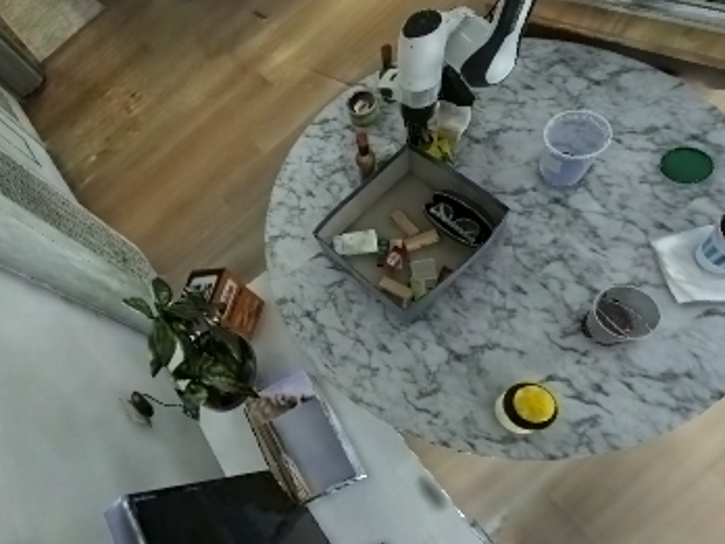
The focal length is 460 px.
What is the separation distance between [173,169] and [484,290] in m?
1.793

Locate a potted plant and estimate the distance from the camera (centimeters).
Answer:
(221, 384), 85.2 centimeters

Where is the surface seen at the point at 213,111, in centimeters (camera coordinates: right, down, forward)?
(-83.3, -87.9, 235.5)

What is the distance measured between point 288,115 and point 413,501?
1822 mm

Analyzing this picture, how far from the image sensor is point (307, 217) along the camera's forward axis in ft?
3.948

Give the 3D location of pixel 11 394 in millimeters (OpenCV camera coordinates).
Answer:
(-693, 244, 789)

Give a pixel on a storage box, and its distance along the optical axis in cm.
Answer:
[415, 176], 120.5 cm

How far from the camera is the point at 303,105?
2290 mm

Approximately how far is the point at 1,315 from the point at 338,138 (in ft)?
3.174

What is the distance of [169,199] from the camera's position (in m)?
2.182

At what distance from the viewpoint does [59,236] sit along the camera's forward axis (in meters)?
1.140

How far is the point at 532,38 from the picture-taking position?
132.2 centimetres

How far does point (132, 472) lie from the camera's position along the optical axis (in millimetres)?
1012

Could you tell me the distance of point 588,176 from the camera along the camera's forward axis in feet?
3.820

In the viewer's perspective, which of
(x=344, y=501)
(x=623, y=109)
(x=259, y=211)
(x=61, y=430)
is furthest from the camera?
(x=259, y=211)

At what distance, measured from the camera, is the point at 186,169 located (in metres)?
2.235

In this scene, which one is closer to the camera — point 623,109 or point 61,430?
point 61,430

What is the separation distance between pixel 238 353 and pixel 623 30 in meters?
1.164
